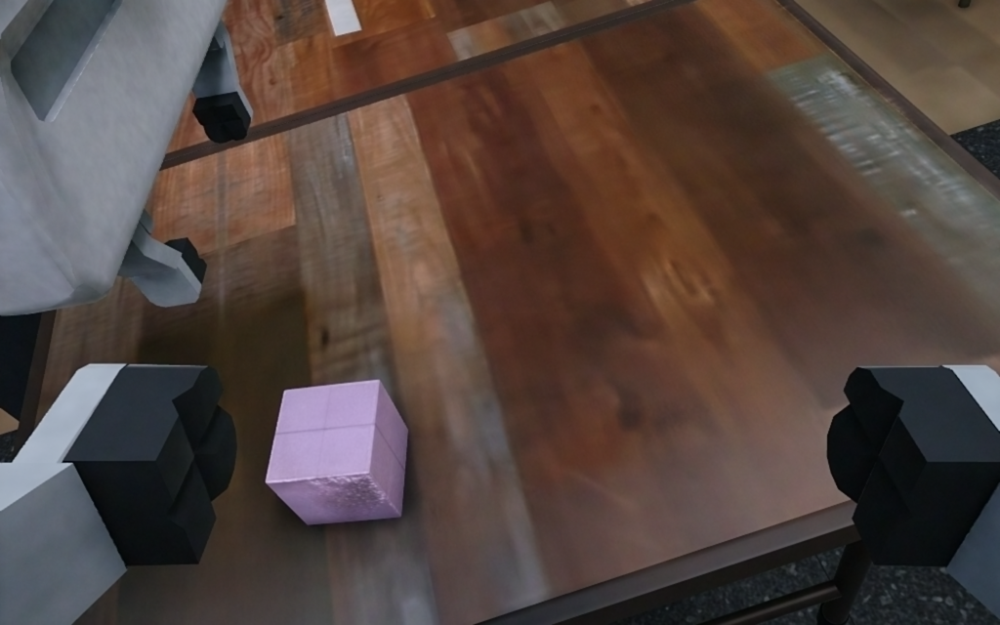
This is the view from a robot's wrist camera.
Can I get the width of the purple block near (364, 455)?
2.8 in
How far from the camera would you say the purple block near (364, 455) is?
12.9 in
